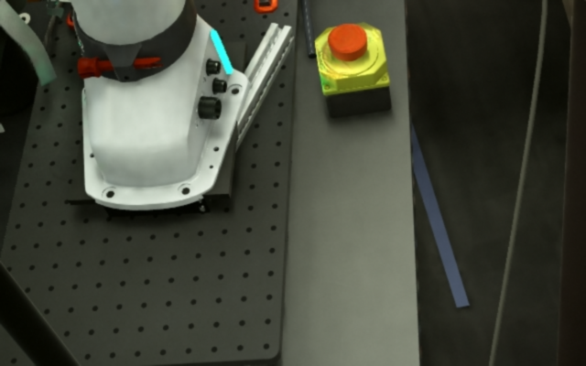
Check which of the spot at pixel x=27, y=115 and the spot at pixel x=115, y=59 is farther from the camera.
the spot at pixel x=27, y=115
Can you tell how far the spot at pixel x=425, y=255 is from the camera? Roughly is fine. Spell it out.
two hundred thirteen centimetres
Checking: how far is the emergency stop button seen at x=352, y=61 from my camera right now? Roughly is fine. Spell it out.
one hundred fifteen centimetres
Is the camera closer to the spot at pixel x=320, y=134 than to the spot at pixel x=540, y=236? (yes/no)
yes
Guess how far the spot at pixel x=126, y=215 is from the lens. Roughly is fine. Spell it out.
one hundred sixteen centimetres
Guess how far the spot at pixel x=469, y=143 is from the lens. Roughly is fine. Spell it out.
two hundred twenty-six centimetres
